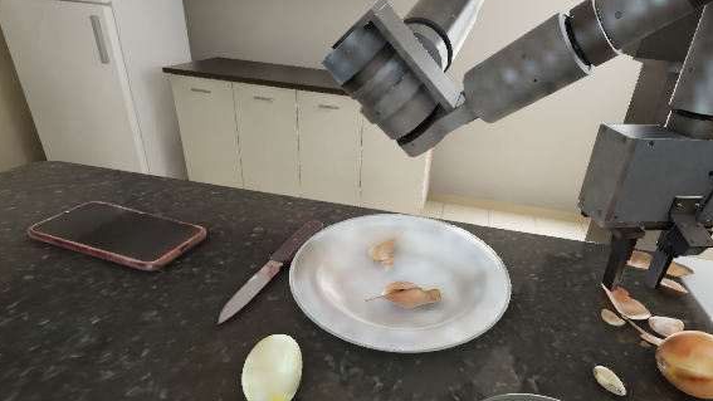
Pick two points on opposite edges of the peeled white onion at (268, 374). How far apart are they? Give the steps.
Physical size ~ 4.0 cm
Endpoints: (242, 374), (300, 374)
Apparent size = 300 - 242 = 58 px
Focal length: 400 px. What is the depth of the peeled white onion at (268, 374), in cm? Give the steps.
Depth = focal length * physical size / apparent size = 400 * 4.0 / 58 = 27.6 cm
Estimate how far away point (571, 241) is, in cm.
55.1
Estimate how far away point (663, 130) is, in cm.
34.9
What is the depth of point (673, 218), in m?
0.353
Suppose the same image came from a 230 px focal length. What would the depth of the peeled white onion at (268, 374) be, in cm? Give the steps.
Depth = focal length * physical size / apparent size = 230 * 4.0 / 58 = 15.9 cm
